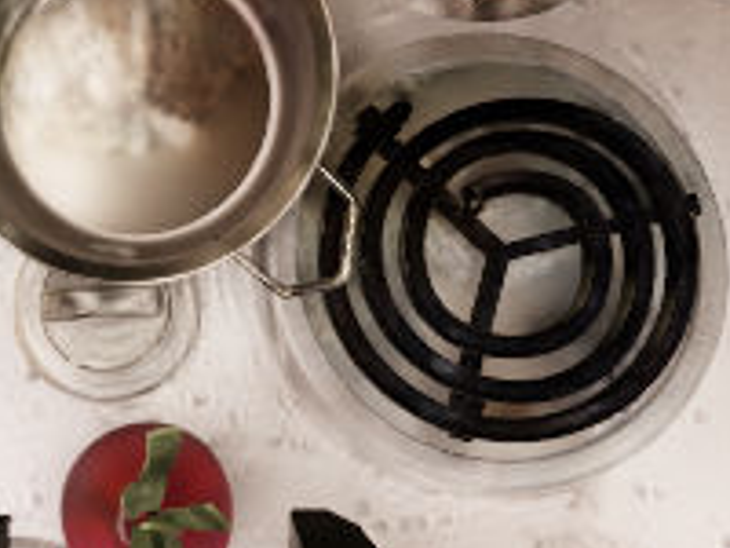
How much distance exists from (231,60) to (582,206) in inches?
4.07

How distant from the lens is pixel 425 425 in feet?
0.730

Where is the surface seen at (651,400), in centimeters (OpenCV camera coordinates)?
(7.3, 3.5, 23.6)

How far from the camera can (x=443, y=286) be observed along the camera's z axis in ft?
0.753

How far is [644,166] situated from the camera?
23.8 centimetres

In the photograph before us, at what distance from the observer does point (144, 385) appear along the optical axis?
0.668 ft

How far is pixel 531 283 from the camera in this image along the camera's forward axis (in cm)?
23.7

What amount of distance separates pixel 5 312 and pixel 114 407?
4.2 centimetres

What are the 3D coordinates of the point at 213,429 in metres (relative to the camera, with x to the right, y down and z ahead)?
(-0.045, 0.045, 0.212)

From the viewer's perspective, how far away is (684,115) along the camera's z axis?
26.4cm

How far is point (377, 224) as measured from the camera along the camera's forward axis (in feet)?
0.701

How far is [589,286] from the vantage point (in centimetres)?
22.8

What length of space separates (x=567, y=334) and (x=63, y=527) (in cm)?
14.5

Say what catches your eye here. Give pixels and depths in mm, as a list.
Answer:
- silver pot (158, 42): 203 mm
- radish (118, 527): 182 mm
